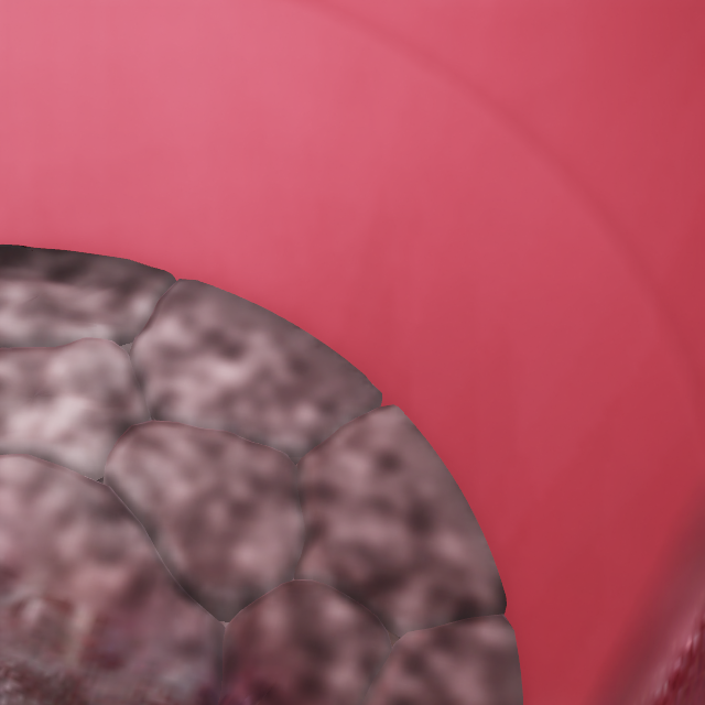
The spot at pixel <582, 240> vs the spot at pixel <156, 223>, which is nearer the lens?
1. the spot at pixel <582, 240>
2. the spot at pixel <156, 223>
1

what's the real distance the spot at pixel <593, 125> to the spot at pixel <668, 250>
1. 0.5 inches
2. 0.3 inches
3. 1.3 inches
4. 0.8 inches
3

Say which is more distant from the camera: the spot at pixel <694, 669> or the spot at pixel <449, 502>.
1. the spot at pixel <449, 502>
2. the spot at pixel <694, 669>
1

